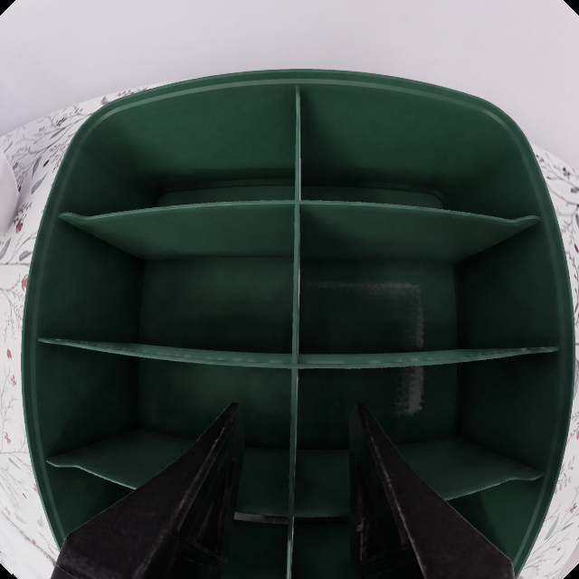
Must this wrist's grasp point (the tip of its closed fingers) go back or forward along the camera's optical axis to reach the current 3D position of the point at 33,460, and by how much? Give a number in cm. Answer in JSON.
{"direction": "back", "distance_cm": 2.9}

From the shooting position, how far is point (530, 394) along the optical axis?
8.6 cm

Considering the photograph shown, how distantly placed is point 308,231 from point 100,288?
11.7 cm

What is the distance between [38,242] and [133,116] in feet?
0.265

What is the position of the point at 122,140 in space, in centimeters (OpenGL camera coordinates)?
(-9.7, 8.7, -12.3)

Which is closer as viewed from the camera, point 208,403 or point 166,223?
point 166,223

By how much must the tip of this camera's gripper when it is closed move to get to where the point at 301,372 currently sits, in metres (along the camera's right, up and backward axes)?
(0.004, 0.001, -0.055)

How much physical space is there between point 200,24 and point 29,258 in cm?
26.5

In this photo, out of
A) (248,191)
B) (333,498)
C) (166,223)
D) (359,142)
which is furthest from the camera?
(248,191)

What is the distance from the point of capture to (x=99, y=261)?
0.128 metres

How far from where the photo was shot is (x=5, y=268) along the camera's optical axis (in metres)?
0.180

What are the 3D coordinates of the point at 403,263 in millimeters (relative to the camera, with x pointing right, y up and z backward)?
(71, 16, -161)

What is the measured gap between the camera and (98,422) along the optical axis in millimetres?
115

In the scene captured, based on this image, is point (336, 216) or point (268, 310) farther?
point (268, 310)

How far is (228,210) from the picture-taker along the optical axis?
4.05 inches

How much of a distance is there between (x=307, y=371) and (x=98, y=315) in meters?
0.123

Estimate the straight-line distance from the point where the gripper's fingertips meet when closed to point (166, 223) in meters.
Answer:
0.098

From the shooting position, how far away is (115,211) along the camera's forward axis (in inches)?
5.43

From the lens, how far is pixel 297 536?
0.389 ft

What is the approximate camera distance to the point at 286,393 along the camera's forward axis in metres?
0.149

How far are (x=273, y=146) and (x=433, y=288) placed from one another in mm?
130

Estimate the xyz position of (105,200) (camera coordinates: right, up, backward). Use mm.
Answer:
(-106, 51, -128)

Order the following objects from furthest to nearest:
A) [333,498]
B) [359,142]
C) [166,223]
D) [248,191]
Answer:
[248,191] > [359,142] > [166,223] > [333,498]

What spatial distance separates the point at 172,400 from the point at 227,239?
10.4 centimetres

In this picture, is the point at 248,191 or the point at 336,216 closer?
the point at 336,216

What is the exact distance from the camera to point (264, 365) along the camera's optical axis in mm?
87

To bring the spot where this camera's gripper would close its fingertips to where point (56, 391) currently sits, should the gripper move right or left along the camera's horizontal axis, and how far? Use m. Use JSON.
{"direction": "left", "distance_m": 0.113}
